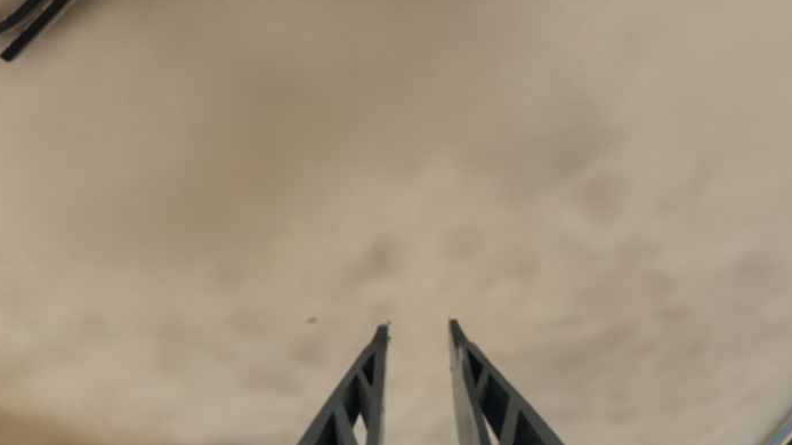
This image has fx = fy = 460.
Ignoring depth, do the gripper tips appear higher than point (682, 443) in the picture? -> Yes.
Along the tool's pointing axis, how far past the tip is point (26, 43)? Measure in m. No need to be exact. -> 0.02 meters.
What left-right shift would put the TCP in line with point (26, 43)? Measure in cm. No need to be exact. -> Left 8 centimeters.
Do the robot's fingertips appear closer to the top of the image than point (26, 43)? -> No.
